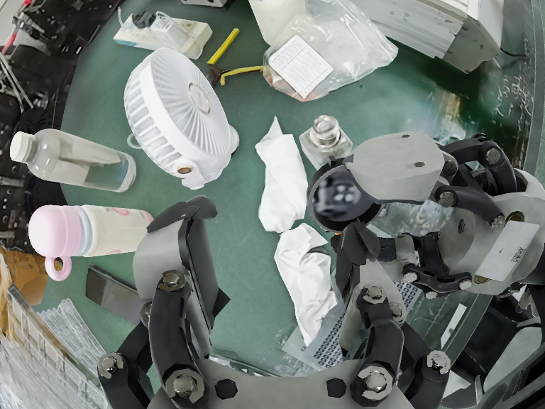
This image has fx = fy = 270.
For alignment with the white cloth at (309, 265), the direction of travel is right.
The labelled plastic bag at (307, 45) is at a depth of 32.6 centimetres.
In camera coordinates, the clear water bottle at (74, 158) has a depth of 28.3 centimetres.
Relative to my fingers, the white desk fan at (162, 82) is on my left.
In the pointing direction, the distance still to close between the jaws and the white desk fan at (162, 82) is 13.1 centimetres.
